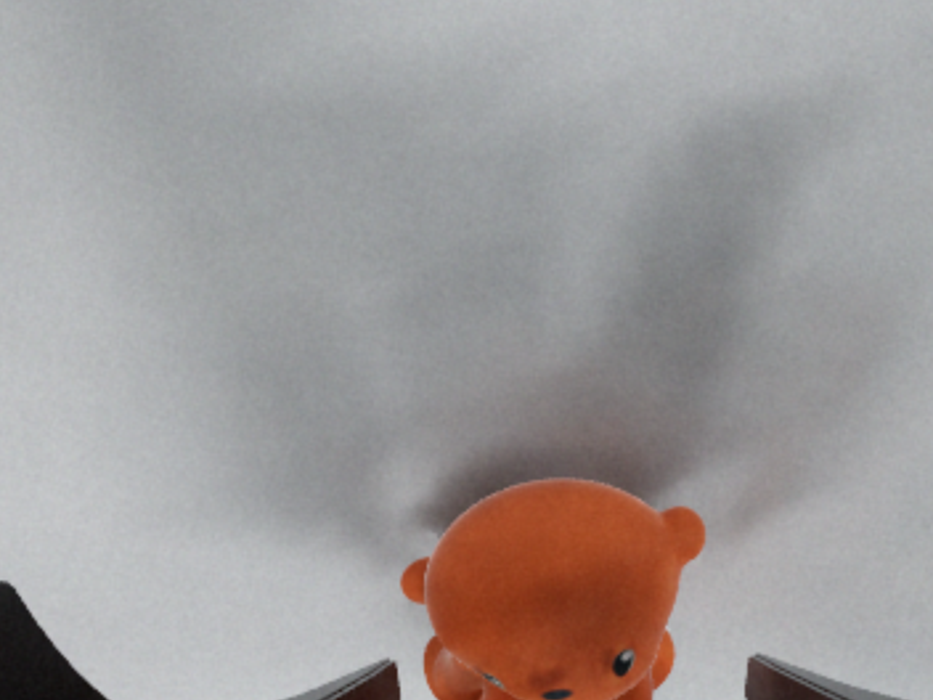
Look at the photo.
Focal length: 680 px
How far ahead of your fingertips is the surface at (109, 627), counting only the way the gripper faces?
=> 31 millimetres
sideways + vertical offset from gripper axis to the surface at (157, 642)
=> 113 millimetres left and 31 millimetres down
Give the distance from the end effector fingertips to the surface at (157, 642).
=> 121 millimetres
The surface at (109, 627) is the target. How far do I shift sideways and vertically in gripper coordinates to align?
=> 122 millimetres left and 21 millimetres down
